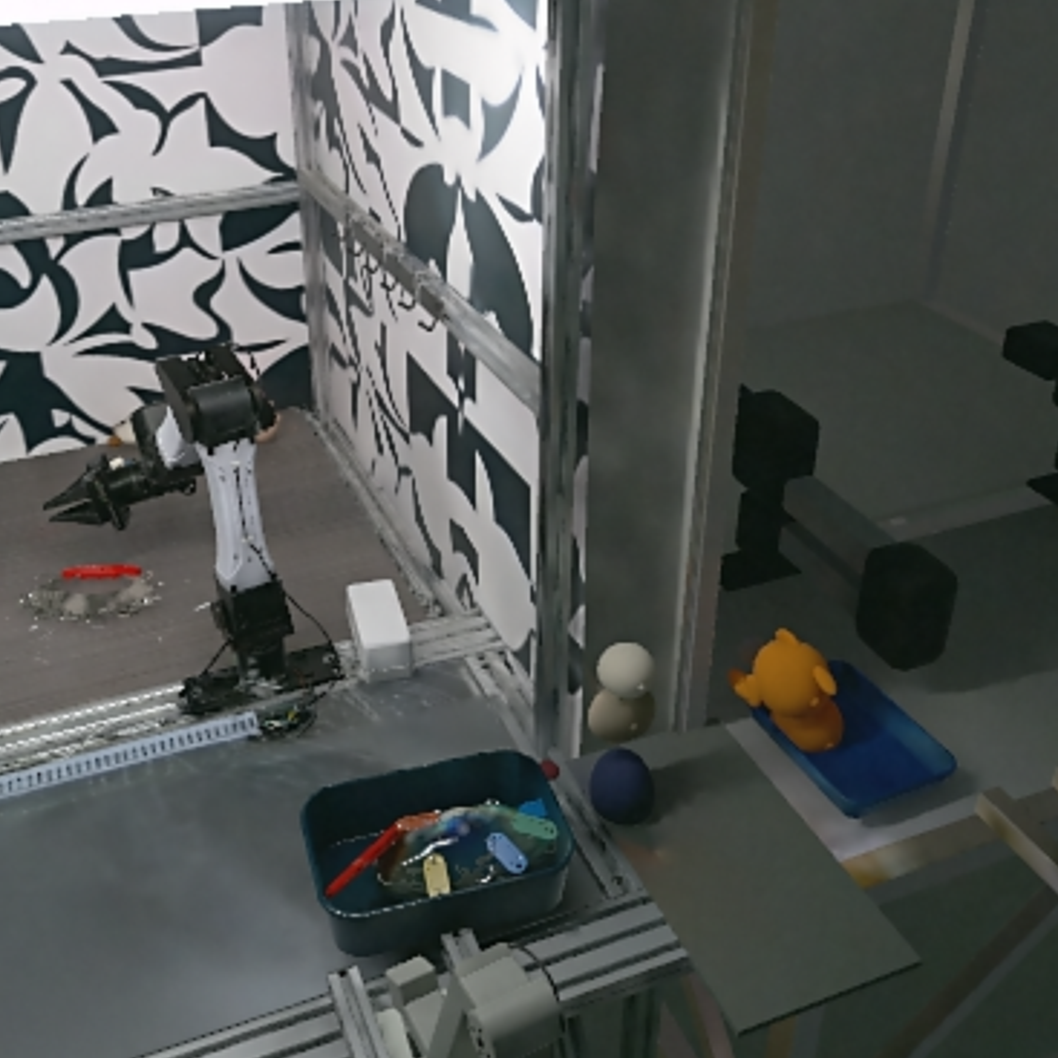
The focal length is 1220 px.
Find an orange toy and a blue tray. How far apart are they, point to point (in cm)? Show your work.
Orange toy: pixel (782, 664), depth ≈ 142.3 cm
Blue tray: pixel (886, 742), depth ≈ 146.8 cm
Difference across the image ≈ 17.2 cm
Depth difference = 146.8 - 142.3 = 4.5 cm
Straight-line distance = √(difference across the image² + depth difference²) = √(17.2² + 4.5²) = 17.8 cm
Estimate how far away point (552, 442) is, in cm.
125.6
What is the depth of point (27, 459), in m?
2.12
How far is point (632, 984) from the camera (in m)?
1.21
